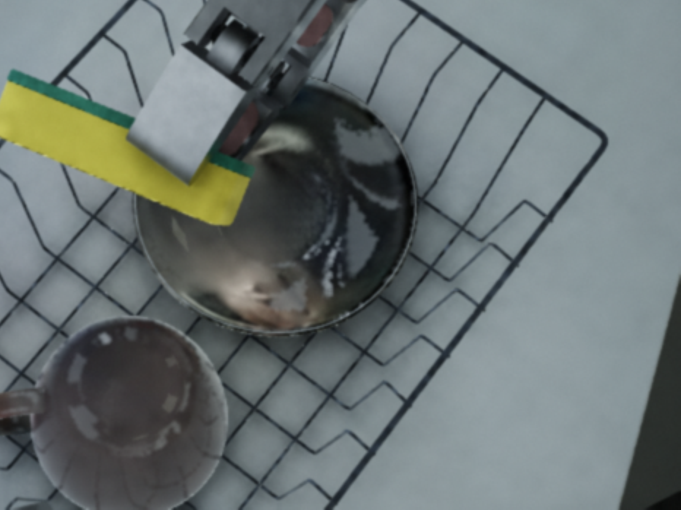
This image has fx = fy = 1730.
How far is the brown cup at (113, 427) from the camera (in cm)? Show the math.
Actual span ≈ 10.3 cm
Edges: (46, 474), (210, 361)
Apparent span = √((210 − 46)² + (474 − 361)²) = 199 px
Distance from the camera = focal length × actual span / apparent span = 1730 × 10.3 / 199 = 89.5 cm
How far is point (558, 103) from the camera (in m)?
0.92
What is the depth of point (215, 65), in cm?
69.8
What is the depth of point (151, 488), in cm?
87.7
